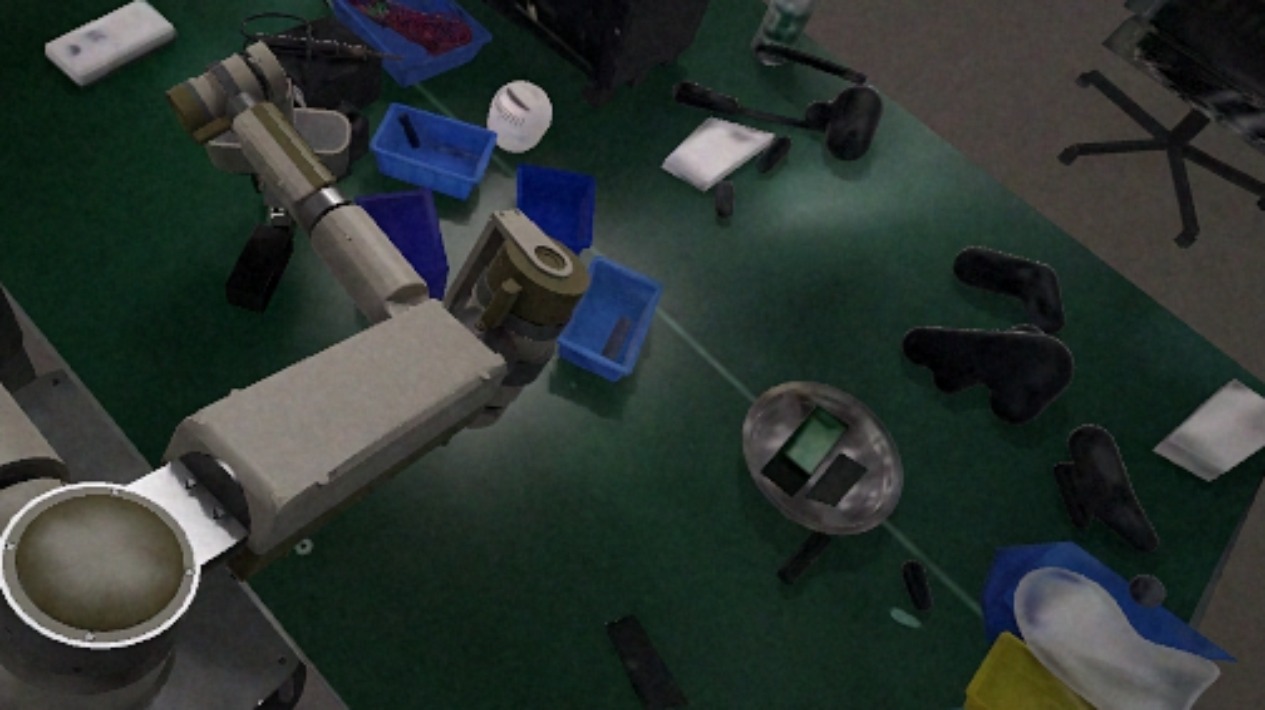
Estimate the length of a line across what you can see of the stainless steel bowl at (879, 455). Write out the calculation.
True span ≈ 18.7 cm
Edges: (760, 396), (883, 519)
Span in pixels = √((883 - 760)² + (519 - 396)²) = 174 px
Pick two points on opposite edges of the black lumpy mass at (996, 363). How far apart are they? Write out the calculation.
True span ≈ 17.7 cm
Edges: (922, 326), (1058, 394)
Span in pixels = √((1058 - 922)² + (394 - 326)²) = 152 px
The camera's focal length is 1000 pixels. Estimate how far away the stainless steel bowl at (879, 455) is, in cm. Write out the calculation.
Distance from the camera = focal length × true span / span in pixels = 1000 × 18.7 / 174 = 107.5 cm
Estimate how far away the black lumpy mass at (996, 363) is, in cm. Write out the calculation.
Distance from the camera = focal length × true span / span in pixels = 1000 × 17.7 / 152 = 116.4 cm
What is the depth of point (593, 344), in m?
1.208
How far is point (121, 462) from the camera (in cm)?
141.4
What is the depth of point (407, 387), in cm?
57.5
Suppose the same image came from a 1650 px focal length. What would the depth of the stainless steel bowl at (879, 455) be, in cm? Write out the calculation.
Distance from the camera = focal length × true span / span in pixels = 1650 × 18.7 / 174 = 177.3 cm
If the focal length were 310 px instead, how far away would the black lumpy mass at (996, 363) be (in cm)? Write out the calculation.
Distance from the camera = focal length × true span / span in pixels = 310 × 17.7 / 152 = 36.1 cm
